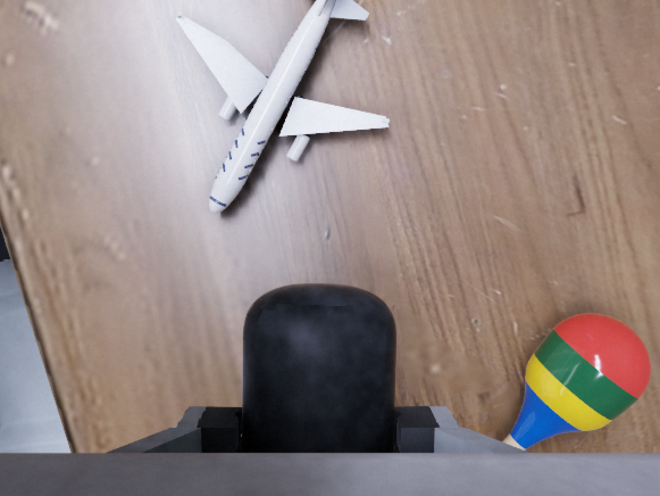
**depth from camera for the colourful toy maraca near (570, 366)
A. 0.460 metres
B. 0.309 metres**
B.

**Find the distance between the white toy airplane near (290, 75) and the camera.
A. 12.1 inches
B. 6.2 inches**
A.

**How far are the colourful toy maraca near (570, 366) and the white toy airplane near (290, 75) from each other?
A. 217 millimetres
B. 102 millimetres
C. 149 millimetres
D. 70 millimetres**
A.

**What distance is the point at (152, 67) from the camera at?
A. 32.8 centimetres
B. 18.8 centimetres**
A.

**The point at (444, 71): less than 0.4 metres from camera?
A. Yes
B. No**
A.

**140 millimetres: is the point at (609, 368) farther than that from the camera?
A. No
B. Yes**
B.

